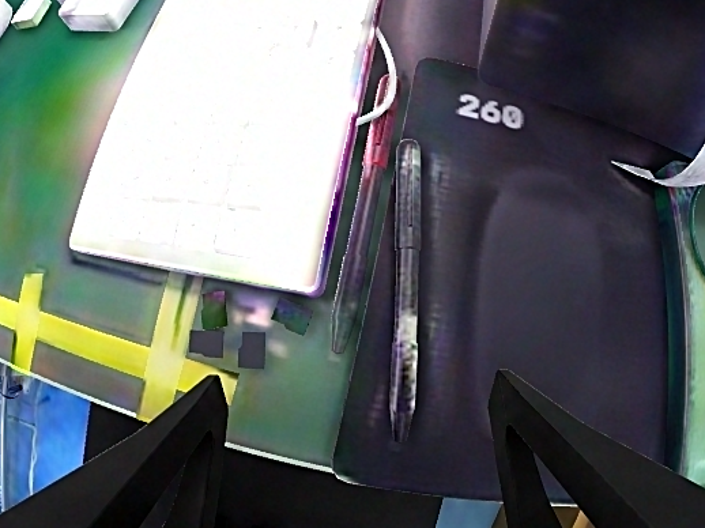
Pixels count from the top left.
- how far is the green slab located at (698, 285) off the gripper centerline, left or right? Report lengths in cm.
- Right: 16.2 cm
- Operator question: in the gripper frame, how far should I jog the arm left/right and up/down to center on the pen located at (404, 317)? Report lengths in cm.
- Right: 1.9 cm and down: 1.4 cm
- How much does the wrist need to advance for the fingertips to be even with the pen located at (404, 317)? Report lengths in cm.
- Roughly 5.3 cm
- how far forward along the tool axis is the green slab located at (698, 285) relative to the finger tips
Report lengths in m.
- Roughly 0.053 m
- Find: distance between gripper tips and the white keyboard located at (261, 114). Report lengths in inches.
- Roughly 4.8 in
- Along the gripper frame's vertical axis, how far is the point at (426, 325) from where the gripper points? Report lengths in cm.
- Down: 2.2 cm
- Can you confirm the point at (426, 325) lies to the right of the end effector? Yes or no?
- Yes
